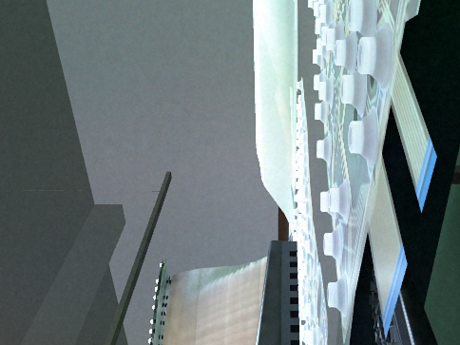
For the fingers to line up with point (340, 193), the hand should shift 0.3cm right.
The white keypad membrane sheet at (314, 307) sits 13.0cm from the gripper's fingertips.
The remaining forward travel before the fingers are even with point (313, 275) is 10.1cm.
Only counting the approach direction, point (340, 193) is forward of the fingertip plane by 1.5cm.
